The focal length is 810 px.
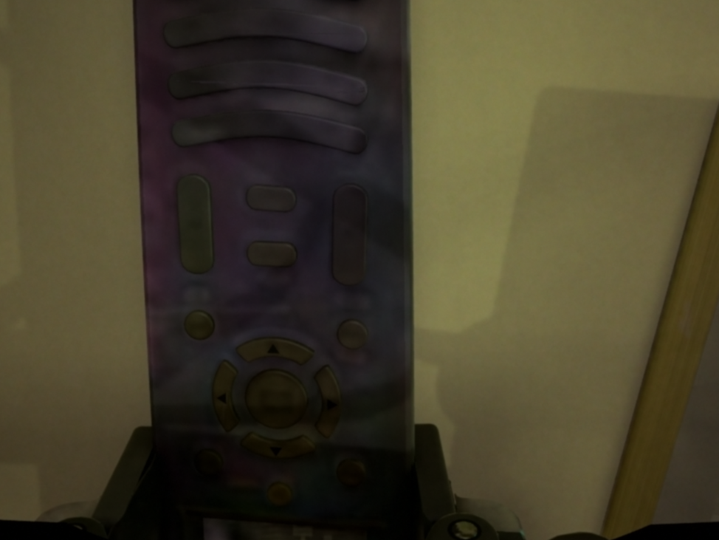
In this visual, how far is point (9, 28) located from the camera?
0.182 meters

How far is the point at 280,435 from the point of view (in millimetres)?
169

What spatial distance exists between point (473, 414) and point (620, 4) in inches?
4.05

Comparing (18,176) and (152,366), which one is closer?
(152,366)

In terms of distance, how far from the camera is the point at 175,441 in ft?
0.565

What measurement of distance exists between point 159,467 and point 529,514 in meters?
0.100

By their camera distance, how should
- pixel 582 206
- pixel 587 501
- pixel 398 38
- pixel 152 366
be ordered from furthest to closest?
1. pixel 587 501
2. pixel 582 206
3. pixel 152 366
4. pixel 398 38

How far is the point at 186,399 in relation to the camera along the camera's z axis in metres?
0.169

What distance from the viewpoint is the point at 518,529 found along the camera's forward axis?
15.3 centimetres

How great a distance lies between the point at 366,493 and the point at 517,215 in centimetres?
7.3

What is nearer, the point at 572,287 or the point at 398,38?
the point at 398,38

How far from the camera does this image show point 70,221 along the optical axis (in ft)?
0.642

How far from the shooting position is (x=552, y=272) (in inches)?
7.67

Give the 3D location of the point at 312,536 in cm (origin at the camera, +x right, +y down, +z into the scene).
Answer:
(-1.0, 5.8, 17.8)

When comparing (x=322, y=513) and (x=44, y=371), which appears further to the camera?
(x=44, y=371)

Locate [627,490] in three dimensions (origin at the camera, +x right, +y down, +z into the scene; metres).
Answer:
(0.066, 0.054, 0.200)

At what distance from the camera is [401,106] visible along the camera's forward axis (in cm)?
14.7

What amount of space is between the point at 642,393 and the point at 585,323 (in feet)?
0.076

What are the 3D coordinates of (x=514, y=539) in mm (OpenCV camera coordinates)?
(29, 50, 150)

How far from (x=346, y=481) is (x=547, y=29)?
106mm

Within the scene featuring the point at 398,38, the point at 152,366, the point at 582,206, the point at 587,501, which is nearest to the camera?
the point at 398,38

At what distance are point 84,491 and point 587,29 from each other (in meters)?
0.172

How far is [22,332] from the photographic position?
0.205m
